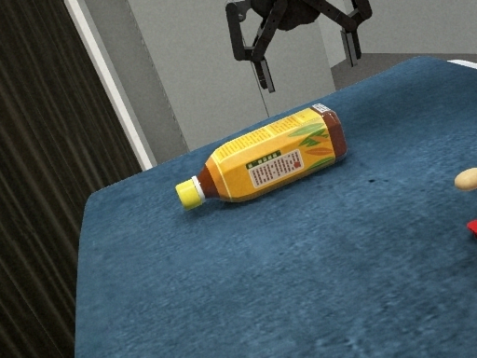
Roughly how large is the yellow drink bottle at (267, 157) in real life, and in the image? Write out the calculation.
Physical size ≈ 18.2 cm
Opposite edges: (196, 189), (341, 126)
Size in pixels = √((341 - 196)² + (189 - 126)²) = 158 px
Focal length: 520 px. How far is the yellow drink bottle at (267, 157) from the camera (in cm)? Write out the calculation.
Depth = focal length · physical size / size in pixels = 520 · 18.2 / 158 = 59.9 cm
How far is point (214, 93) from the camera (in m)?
2.284
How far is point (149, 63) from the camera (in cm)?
212.1
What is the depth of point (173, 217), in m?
0.643
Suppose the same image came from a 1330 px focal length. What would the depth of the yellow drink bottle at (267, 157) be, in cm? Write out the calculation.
Depth = focal length · physical size / size in pixels = 1330 · 18.2 / 158 = 153.2 cm
